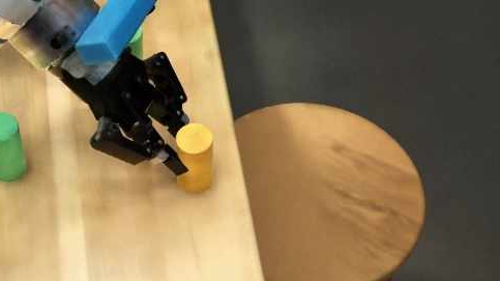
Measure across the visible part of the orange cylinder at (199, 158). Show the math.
Actual size ≈ 3.6 cm
Endpoints: (179, 158), (213, 158)
Size in pixels = 213 - 179 = 34 px
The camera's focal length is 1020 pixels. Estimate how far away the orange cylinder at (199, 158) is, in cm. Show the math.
Depth = focal length · actual size / size in pixels = 1020 · 3.6 / 34 = 108.0 cm
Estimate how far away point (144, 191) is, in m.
1.088
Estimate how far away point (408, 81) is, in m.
2.495
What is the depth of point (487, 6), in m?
2.626
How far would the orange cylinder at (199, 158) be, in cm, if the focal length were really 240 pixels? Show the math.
Depth = focal length · actual size / size in pixels = 240 · 3.6 / 34 = 25.4 cm
